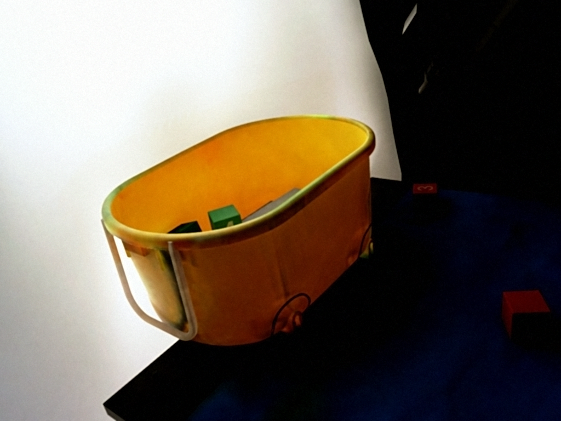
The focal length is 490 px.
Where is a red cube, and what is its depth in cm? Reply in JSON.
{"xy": [429, 199], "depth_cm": 61.1}
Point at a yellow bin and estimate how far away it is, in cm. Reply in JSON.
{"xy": [307, 243], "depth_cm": 43.6}
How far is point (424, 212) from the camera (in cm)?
62.1
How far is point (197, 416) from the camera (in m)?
0.39
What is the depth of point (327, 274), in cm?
47.7
